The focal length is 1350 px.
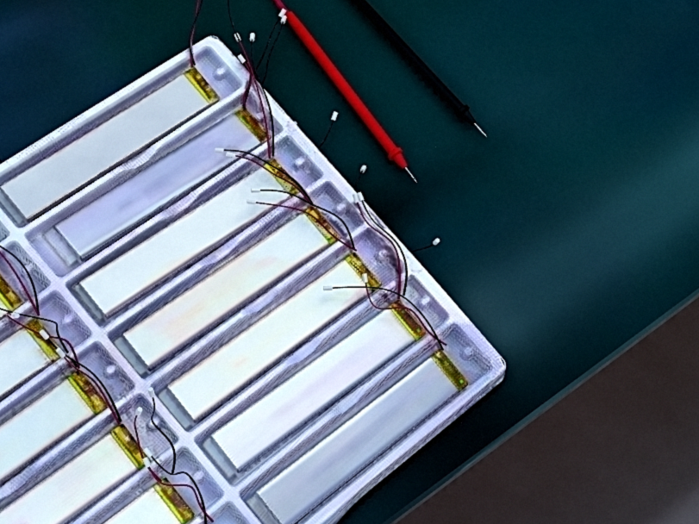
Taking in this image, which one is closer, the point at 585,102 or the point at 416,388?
the point at 416,388

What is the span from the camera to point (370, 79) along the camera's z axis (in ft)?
2.589

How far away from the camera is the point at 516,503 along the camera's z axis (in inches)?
59.41

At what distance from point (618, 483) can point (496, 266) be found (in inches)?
33.94

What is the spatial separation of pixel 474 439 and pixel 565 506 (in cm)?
85.4

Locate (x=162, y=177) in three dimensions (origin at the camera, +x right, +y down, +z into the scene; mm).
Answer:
(-97, -44, 703)

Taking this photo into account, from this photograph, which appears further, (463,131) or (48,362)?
(463,131)

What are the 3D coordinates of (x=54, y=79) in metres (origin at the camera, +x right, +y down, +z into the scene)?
(-0.162, -0.101, 0.741)

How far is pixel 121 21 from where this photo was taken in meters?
0.768

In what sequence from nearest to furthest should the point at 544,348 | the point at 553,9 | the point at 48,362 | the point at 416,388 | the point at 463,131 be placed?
the point at 48,362 < the point at 416,388 < the point at 544,348 < the point at 463,131 < the point at 553,9

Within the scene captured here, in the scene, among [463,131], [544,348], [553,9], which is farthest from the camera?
[553,9]

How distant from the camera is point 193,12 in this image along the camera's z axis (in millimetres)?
782

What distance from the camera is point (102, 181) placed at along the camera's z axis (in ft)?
2.268

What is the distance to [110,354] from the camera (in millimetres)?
654

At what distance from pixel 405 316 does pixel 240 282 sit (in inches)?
3.45

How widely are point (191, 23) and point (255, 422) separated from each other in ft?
0.821

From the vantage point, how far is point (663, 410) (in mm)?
1603

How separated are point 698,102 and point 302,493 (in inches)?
14.32

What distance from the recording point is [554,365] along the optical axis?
735 millimetres

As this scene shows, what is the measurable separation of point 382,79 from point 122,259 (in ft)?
0.668

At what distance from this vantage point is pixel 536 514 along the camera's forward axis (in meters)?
1.509

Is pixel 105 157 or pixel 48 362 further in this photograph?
pixel 105 157

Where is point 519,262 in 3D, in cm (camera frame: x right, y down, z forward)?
(9.4, 0.0, 75.8)
